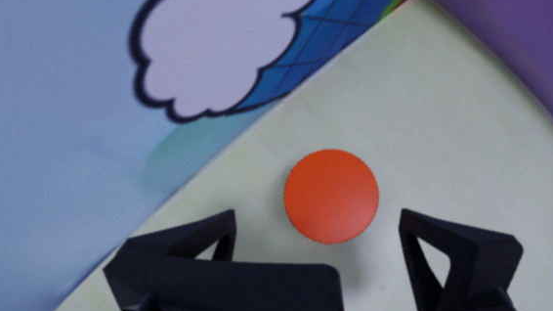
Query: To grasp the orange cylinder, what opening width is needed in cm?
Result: 5.1
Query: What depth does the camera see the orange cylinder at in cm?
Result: 16.8
